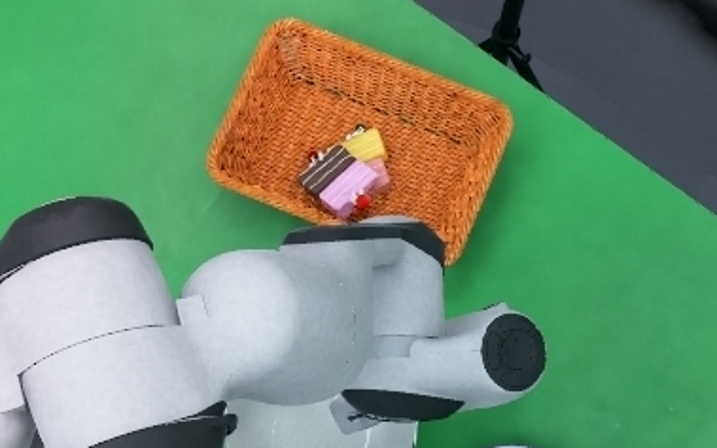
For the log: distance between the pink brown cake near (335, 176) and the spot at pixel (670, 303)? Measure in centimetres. 41 cm
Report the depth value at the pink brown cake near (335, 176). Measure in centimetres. 169 cm
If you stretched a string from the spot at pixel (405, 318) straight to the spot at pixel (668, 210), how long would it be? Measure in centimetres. 56 cm
